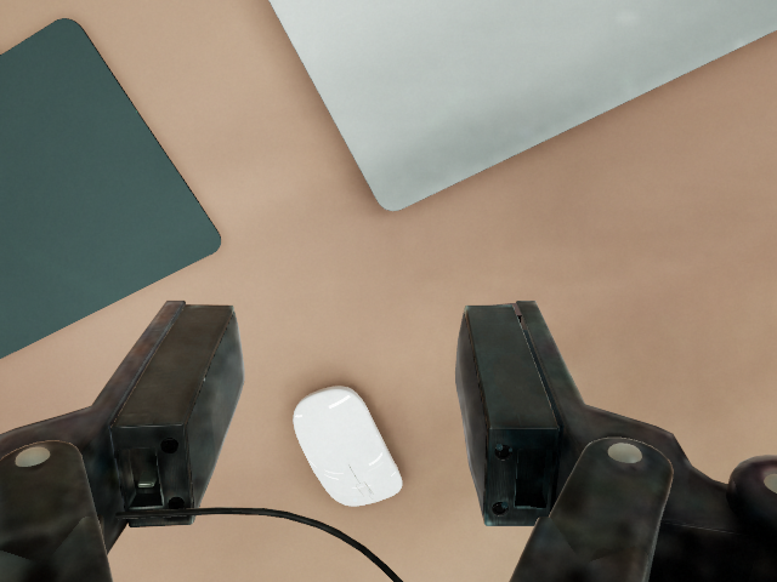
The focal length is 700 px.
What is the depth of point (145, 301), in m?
0.486
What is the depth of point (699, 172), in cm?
44.6
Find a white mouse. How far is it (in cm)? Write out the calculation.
Pixel: (329, 416)
Opposite edges: (309, 465), (378, 431)
Size in pixels = sqrt((378 - 309)^2 + (465 - 431)^2) = 77 px
Physical size ≈ 6.0 cm
Depth = focal length * physical size / size in pixels = 700 * 6.0 / 77 = 54.5 cm
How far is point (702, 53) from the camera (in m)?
0.400
